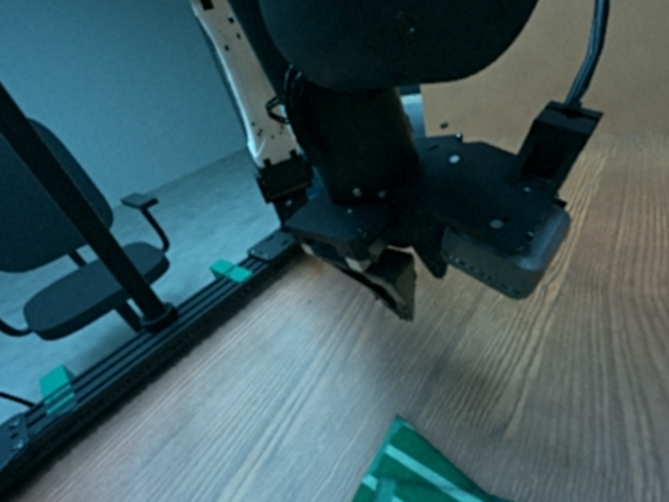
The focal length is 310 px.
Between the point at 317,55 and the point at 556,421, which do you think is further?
the point at 556,421

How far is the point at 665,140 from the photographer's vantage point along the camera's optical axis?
1.717 feet

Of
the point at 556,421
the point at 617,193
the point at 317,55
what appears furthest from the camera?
the point at 617,193

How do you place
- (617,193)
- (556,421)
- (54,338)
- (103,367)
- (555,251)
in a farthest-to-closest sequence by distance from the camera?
(54,338), (617,193), (103,367), (556,421), (555,251)

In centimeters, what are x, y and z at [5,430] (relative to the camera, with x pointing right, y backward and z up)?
(-33.8, -36.0, -18.4)

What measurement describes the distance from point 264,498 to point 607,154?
74.4 centimetres

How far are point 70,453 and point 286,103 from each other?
442 mm

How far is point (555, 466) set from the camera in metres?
0.22

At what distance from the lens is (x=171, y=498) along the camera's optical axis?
0.29 meters

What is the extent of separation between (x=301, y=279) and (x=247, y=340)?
121 mm

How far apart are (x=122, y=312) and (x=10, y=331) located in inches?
12.72

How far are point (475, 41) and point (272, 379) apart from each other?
0.36 metres

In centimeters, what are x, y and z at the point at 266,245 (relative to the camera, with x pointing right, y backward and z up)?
(-10.9, -52.7, 1.1)

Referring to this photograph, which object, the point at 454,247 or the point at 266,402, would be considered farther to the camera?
the point at 266,402

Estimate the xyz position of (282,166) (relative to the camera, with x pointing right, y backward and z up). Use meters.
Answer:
(-0.071, -0.446, 0.124)

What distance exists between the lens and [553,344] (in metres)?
0.29

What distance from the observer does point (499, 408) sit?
26.2 centimetres

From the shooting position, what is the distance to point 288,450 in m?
0.29

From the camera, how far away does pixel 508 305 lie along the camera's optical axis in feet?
1.12

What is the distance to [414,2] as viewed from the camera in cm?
5.7

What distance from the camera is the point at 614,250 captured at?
14.07 inches

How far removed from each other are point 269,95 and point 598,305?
443 millimetres
